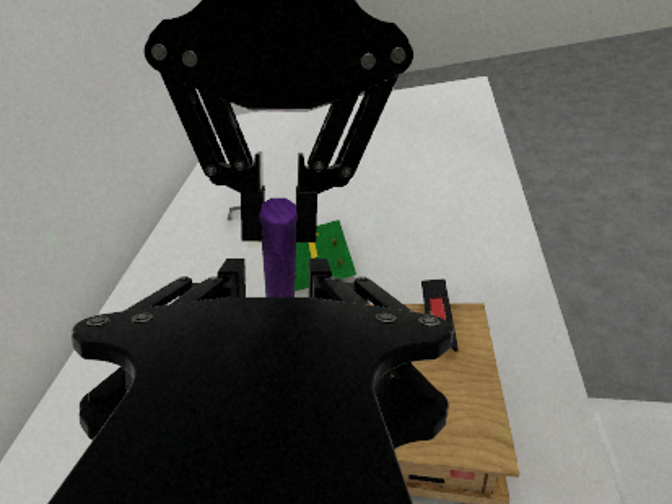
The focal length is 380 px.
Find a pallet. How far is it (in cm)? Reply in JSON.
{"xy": [498, 503], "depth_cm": 21.6}
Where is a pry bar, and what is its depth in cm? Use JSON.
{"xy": [275, 213], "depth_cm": 14.0}
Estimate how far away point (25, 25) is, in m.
0.41
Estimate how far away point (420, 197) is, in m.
0.46
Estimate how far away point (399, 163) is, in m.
0.52
